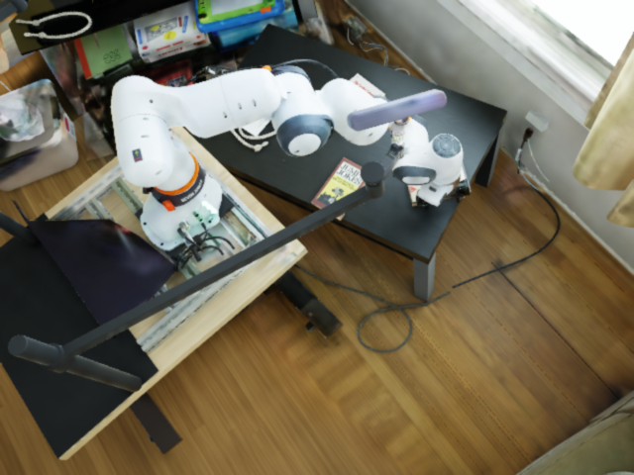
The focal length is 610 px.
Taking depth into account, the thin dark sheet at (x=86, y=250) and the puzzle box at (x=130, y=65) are 1.07 m apart.
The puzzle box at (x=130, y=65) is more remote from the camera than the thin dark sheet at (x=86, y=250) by 0.80 m.
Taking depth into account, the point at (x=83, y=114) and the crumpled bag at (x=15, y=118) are 0.29 m apart.
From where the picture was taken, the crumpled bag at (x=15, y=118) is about 2.53 m away.
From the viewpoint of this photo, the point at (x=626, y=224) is 1.41 m away.
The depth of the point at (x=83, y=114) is 2.73 m.
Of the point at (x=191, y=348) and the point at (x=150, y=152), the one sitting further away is the point at (x=191, y=348).
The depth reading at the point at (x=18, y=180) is 2.59 m.
